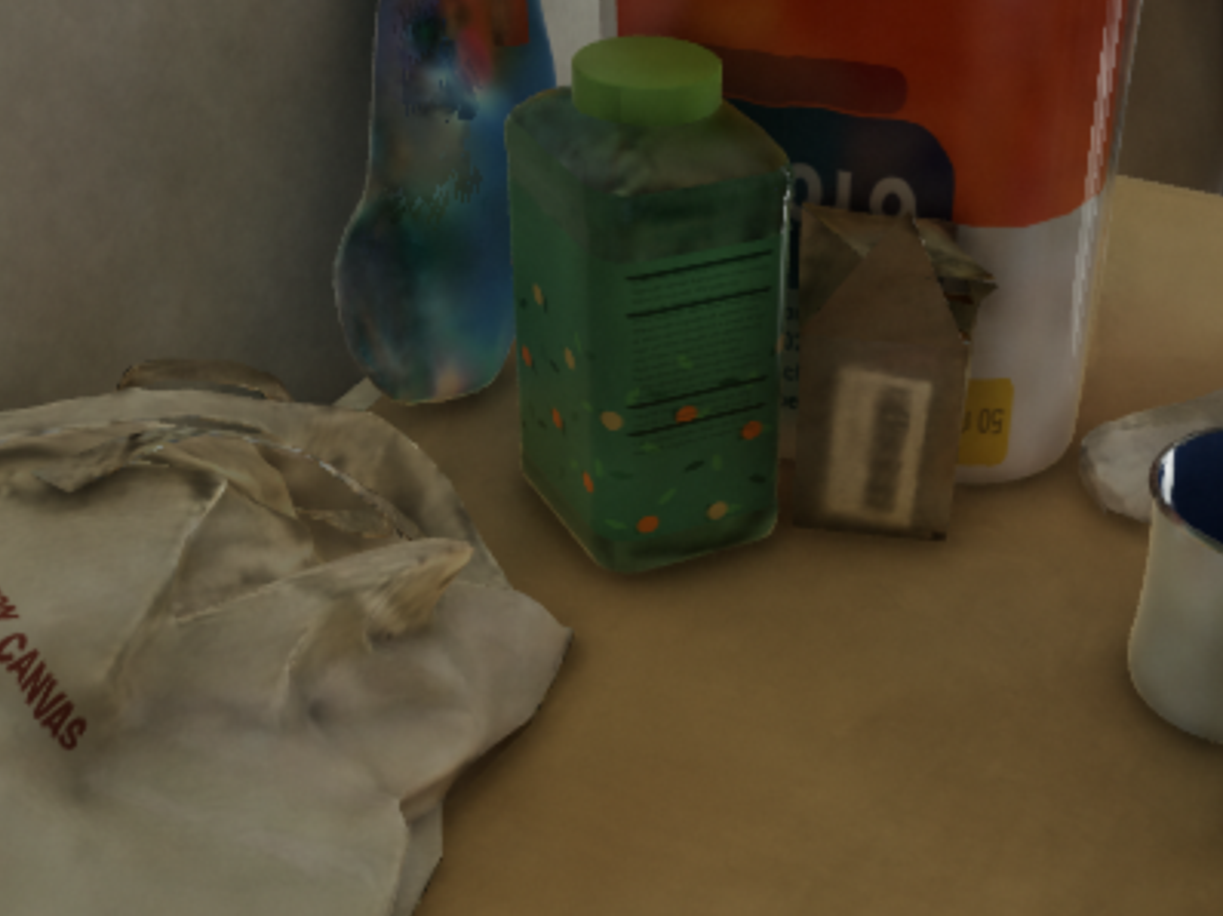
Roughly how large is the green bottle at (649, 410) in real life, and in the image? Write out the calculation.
Actual span ~ 17.7 cm
Opposite edges: (649, 126), (649, 568)
Span in pixels = 568 - 126 = 442 px
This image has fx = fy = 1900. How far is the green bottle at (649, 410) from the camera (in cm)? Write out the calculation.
Depth = focal length * actual span / span in pixels = 1900 * 17.7 / 442 = 76.1 cm
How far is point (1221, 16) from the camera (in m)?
1.674
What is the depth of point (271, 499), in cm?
72.7
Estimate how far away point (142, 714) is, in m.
0.617
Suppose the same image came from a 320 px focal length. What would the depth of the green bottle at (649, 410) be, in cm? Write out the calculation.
Depth = focal length * actual span / span in pixels = 320 * 17.7 / 442 = 12.8 cm
